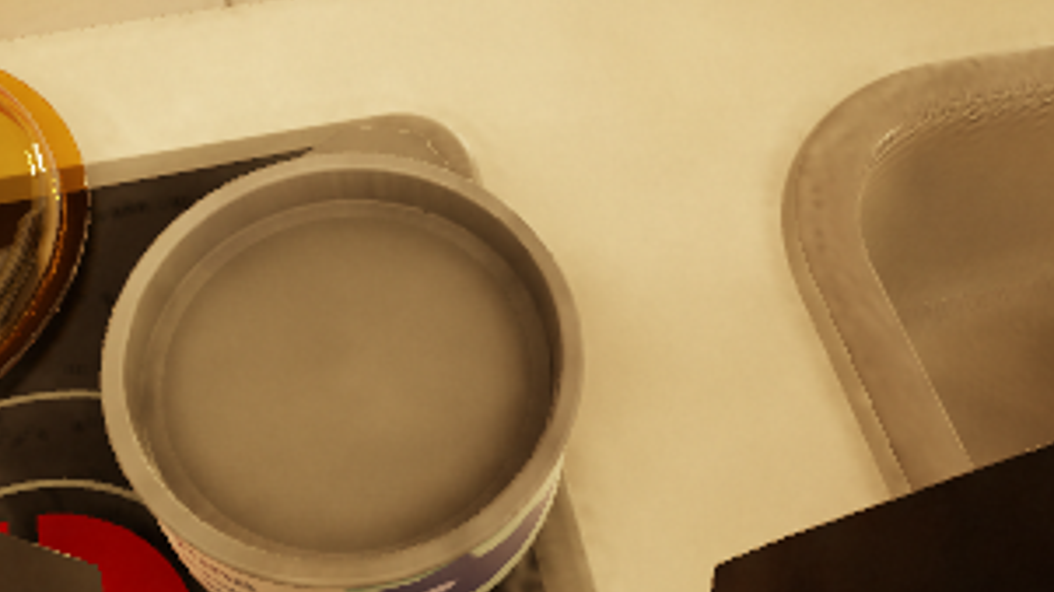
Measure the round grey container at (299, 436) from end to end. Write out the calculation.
Physical size ≈ 6.9 cm
Edge pixels: (219, 189), (490, 587)
Size in the image = √((490 - 219)² + (587 - 189)²) = 482 px
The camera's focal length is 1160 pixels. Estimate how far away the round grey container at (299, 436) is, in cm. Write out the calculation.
Distance = focal length × physical size / size in the image = 1160 × 6.9 / 482 = 16.6 cm
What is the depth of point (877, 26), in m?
0.235
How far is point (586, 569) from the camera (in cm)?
17.0
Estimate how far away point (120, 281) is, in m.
0.197
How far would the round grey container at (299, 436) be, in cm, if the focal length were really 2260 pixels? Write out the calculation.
Distance = focal length × physical size / size in the image = 2260 × 6.9 / 482 = 32.4 cm
